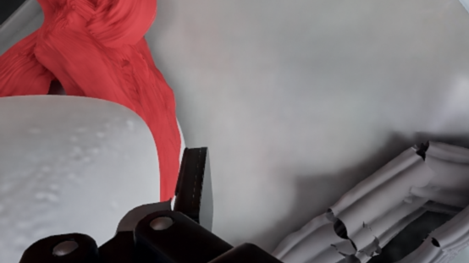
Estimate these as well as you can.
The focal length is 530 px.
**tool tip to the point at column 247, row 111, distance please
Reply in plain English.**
Straight-line range from the fingertips to the point at column 247, row 111: 0.210 m.

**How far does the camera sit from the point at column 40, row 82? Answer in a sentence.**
The point at column 40, row 82 appears at a camera distance of 0.306 m.

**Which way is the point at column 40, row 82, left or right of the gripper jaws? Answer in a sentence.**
For alignment with the point at column 40, row 82, the direction of travel is left.

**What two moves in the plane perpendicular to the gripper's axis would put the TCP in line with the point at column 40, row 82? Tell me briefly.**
Shift 0.152 m left and 0.023 m down.

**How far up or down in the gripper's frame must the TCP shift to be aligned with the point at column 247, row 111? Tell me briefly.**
Move the gripper 0.065 m down.

